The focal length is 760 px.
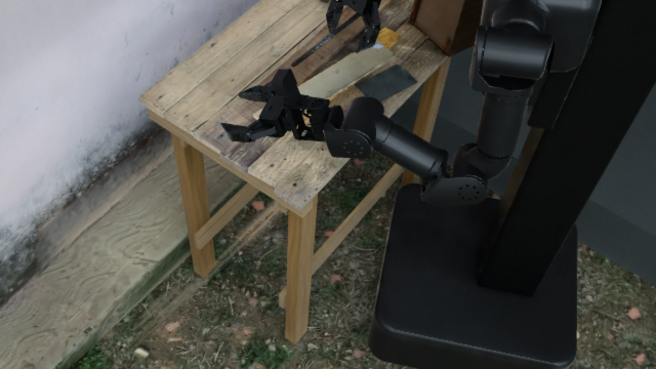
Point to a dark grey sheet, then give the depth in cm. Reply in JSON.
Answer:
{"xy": [399, 75], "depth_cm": 204.3}

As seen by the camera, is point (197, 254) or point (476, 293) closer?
point (476, 293)

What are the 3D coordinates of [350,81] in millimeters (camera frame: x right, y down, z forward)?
(56, -263, 1947)

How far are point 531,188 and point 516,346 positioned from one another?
56.9 cm

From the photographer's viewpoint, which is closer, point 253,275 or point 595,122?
point 595,122

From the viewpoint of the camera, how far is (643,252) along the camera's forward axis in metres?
2.773

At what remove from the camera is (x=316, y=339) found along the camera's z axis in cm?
259.0

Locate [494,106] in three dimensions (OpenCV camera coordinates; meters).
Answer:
(0.323, -0.152, 1.480)

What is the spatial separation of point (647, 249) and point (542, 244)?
81.2 centimetres

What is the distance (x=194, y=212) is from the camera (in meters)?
2.372

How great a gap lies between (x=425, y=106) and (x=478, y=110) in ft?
1.998

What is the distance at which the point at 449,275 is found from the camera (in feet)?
7.918

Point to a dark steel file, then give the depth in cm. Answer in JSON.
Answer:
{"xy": [341, 27], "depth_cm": 212.8}

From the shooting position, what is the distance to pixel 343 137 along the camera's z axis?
1.557m

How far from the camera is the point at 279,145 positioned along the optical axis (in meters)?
1.881

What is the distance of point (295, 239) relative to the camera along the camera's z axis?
2059 mm

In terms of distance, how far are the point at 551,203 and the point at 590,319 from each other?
3.030 feet

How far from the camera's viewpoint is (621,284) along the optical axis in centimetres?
284.0

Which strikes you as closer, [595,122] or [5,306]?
[595,122]
